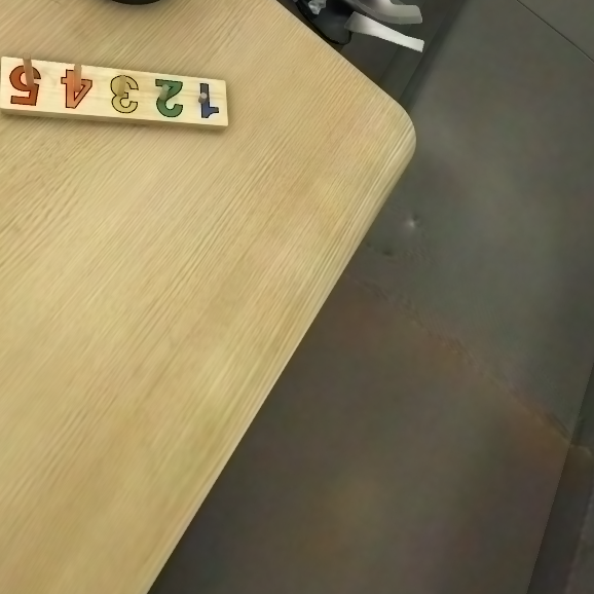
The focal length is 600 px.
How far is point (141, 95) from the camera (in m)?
0.61
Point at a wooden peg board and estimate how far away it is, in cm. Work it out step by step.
Position in the image: (93, 94)
Endpoints: (0, 82), (225, 99)
Apparent size = √((225 - 0)² + (99 - 82)²) = 226 px
Real size ≈ 21.5 cm
Depth = focal length · real size / apparent size = 600 · 21.5 / 226 = 57.1 cm
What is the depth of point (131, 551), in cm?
51.3
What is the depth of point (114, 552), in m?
0.51
